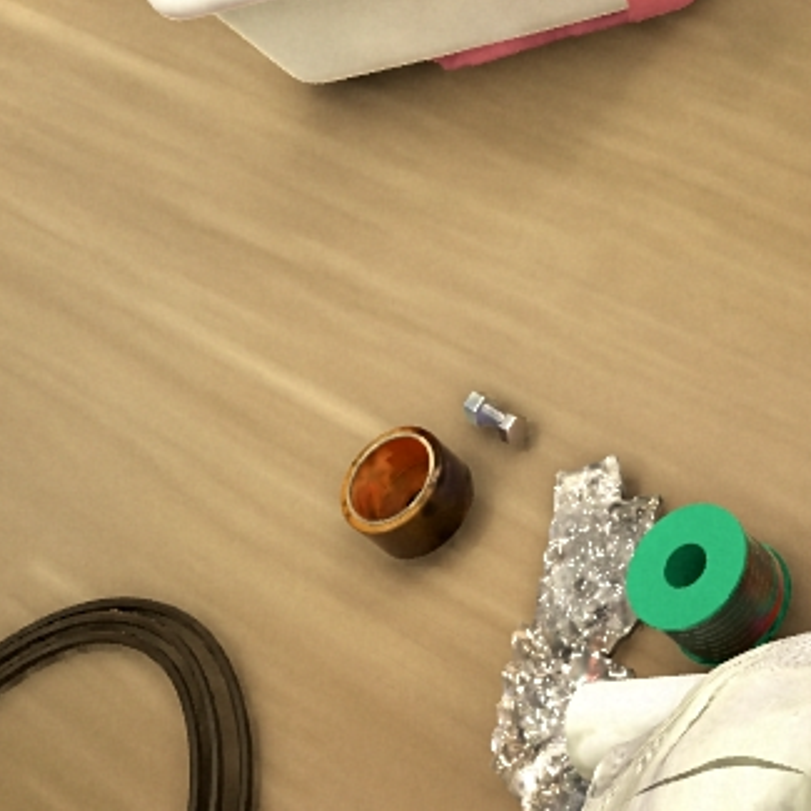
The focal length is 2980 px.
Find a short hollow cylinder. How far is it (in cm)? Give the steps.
Pixel: (437, 472)
Endpoints: (359, 454), (456, 532)
Size in the image = sqrt((456 - 359)**2 + (532 - 454)**2) = 124 px
Real size ~ 5.2 cm
Depth = focal length * real size / size in the image = 2980 * 5.2 / 124 = 125.0 cm
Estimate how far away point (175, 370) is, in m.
1.32
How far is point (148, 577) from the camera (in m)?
1.25
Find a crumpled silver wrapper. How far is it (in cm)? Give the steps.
Pixel: (605, 610)
Endpoints: (580, 643), (616, 456)
Size in the image = sqrt((616 - 580)**2 + (643 - 456)**2) = 190 px
Real size ~ 7.4 cm
Depth = focal length * real size / size in the image = 2980 * 7.4 / 190 = 116.1 cm
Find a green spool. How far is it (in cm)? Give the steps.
Pixel: (709, 550)
Endpoints: (646, 531), (768, 638)
Size in the image = sqrt((768 - 646)**2 + (638 - 531)**2) = 162 px
Real size ~ 5.8 cm
Depth = focal length * real size / size in the image = 2980 * 5.8 / 162 = 106.7 cm
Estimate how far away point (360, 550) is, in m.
1.20
